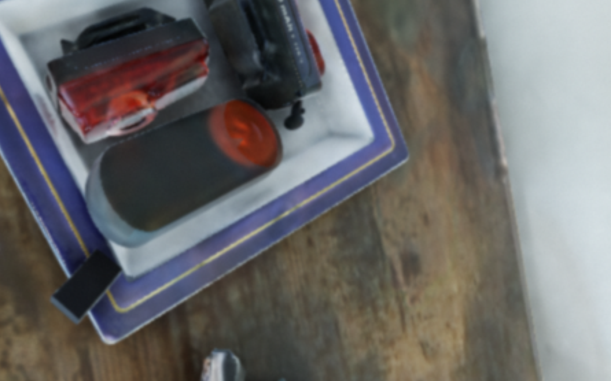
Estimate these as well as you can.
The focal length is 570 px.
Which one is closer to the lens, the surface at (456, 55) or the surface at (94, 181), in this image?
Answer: The surface at (94, 181)
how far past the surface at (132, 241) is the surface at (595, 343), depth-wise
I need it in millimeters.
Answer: ~136 millimetres
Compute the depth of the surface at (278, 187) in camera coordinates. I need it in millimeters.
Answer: ~248 millimetres
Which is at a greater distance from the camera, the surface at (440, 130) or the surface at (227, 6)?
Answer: The surface at (440, 130)
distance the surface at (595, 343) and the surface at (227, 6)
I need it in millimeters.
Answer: ~277 millimetres
